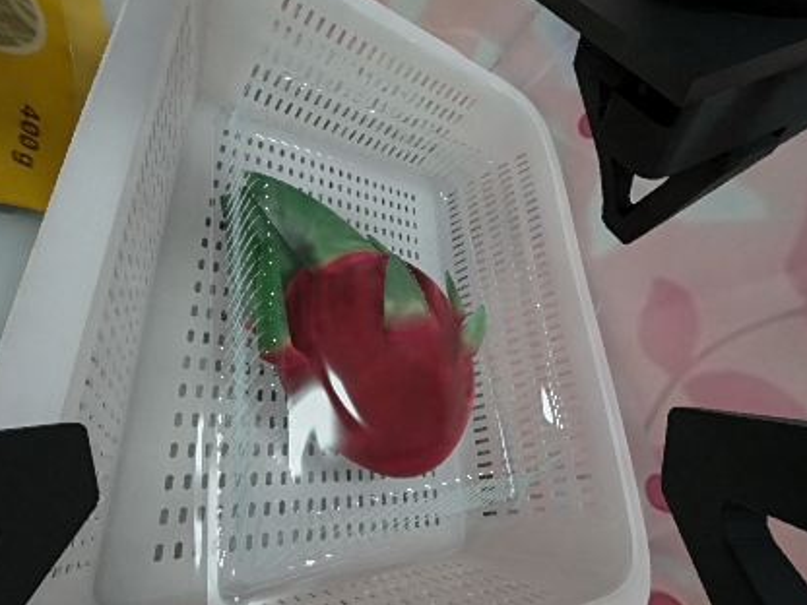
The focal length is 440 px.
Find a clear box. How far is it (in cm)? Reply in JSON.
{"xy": [326, 320], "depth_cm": 15.6}
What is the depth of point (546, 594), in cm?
19.8
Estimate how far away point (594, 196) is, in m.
0.304
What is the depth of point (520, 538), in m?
0.256
